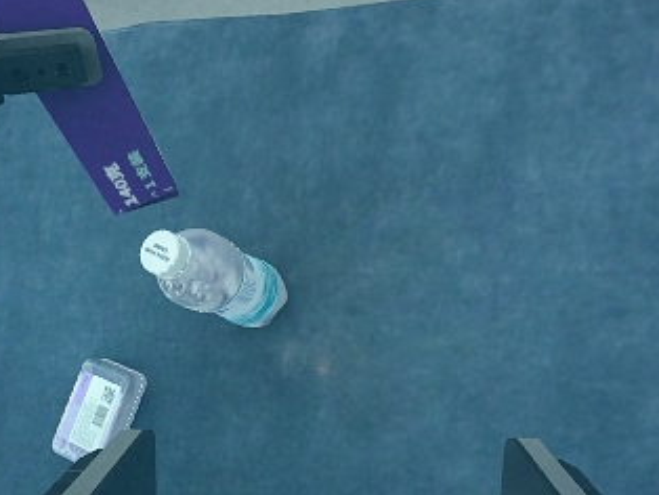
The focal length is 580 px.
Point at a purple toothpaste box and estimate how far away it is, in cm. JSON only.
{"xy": [120, 141], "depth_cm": 27.4}
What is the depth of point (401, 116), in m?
0.536
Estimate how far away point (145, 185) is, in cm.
29.5
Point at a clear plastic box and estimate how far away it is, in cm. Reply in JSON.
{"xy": [84, 428], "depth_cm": 54.1}
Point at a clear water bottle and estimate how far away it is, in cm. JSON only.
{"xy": [219, 277], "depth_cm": 41.5}
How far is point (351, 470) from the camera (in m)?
0.487
